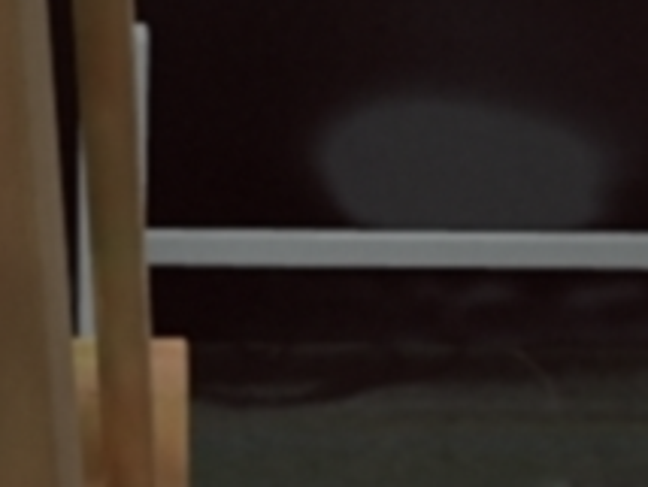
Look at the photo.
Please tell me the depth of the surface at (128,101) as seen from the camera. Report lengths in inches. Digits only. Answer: 9.5
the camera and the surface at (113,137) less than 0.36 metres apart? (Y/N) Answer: Y
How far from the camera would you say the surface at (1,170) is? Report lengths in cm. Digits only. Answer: 9.4
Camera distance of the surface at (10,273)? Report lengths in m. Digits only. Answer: 0.096
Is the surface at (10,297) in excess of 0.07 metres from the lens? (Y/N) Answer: Y
